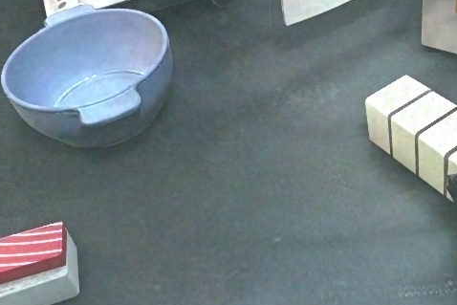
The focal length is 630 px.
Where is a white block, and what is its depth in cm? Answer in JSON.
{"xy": [386, 110], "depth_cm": 39.0}
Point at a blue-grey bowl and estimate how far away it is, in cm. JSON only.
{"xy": [77, 78], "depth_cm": 50.4}
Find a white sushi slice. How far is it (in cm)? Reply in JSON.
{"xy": [432, 110], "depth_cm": 38.5}
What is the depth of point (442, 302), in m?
0.328
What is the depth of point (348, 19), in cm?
54.1
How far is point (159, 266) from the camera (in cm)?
36.7
